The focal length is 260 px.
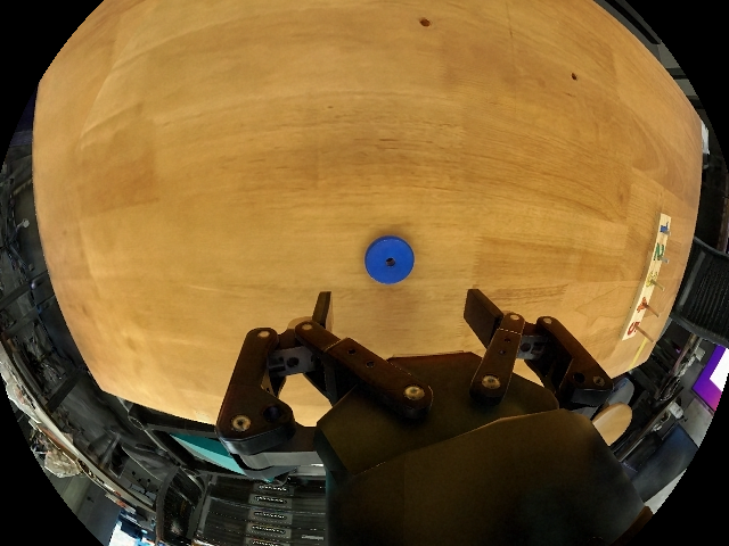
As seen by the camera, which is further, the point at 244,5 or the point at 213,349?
the point at 213,349

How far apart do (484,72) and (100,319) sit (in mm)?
497

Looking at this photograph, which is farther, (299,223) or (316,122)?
(299,223)

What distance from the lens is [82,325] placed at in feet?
0.700

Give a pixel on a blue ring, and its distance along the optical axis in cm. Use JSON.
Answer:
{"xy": [403, 255], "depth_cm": 19.3}

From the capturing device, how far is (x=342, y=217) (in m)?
0.190

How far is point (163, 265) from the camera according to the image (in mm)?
193

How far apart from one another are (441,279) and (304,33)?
0.230 metres

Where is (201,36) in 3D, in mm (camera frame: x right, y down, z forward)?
(-135, -195, 120)

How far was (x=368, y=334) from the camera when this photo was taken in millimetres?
232

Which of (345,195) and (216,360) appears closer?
(345,195)

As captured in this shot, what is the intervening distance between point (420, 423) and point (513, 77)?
9.79 inches

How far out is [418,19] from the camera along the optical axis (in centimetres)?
13.0

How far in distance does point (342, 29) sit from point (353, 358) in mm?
217

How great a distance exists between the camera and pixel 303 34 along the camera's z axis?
13.2 centimetres

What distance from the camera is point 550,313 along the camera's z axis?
9.49 inches

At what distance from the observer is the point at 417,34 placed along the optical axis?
13.6 cm

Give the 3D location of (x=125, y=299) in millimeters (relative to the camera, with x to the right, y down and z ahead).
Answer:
(-267, 30, 203)
